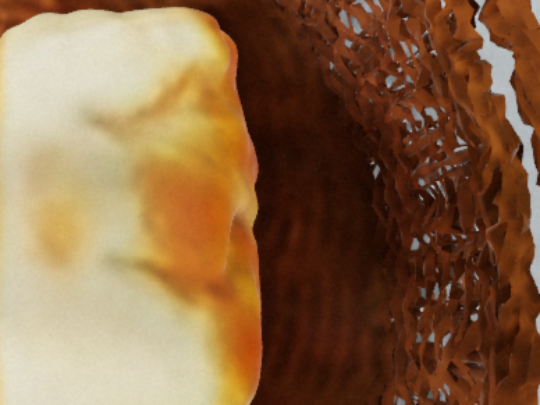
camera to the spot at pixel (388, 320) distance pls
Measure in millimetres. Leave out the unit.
233
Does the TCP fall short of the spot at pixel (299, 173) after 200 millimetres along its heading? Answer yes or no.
No
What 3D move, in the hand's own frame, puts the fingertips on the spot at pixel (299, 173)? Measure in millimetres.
25 right, then 16 down, then 97 forward
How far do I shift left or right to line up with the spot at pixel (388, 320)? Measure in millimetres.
44 right
